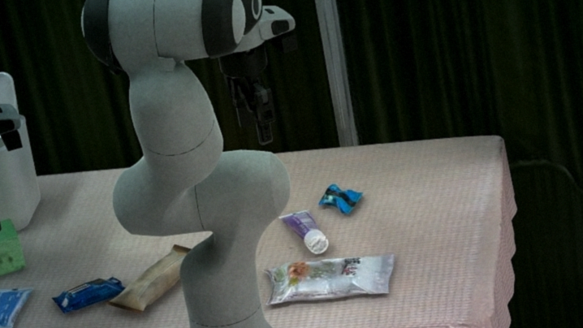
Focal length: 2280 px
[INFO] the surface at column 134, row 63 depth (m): 3.0
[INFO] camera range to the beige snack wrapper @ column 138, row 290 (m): 3.7
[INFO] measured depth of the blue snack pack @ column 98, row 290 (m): 3.7
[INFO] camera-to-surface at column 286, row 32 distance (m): 3.6
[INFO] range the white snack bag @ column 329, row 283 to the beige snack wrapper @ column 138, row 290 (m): 0.3
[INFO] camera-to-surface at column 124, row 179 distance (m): 3.3
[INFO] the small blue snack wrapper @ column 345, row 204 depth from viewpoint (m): 3.9
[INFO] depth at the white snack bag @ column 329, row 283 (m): 3.6
